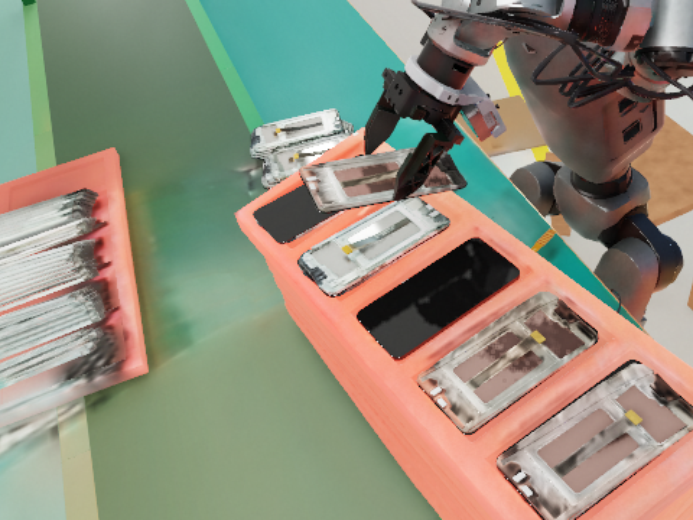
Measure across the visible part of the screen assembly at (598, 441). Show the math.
True span ≈ 7.4 cm
Edges: (571, 404), (627, 480)
Apparent span = √((627 - 571)² + (480 - 404)²) = 94 px
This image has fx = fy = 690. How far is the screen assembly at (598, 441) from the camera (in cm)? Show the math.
Distance from the camera = focal length · true span / apparent span = 690 · 7.4 / 94 = 54.3 cm
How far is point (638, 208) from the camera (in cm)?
110.2
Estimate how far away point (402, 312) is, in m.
0.674
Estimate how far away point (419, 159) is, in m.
0.630
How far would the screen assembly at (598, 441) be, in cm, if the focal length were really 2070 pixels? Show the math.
Distance from the camera = focal length · true span / apparent span = 2070 · 7.4 / 94 = 163.0 cm
